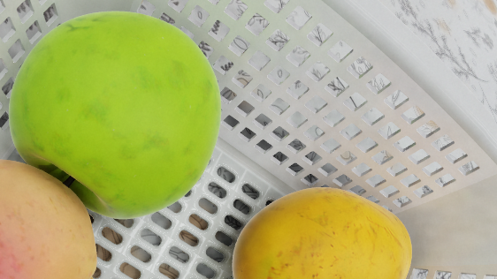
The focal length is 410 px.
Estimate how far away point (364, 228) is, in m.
0.154
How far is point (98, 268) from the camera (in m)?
0.175
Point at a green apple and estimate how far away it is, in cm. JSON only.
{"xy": [109, 134], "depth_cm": 11.3}
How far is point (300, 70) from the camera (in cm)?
16.1
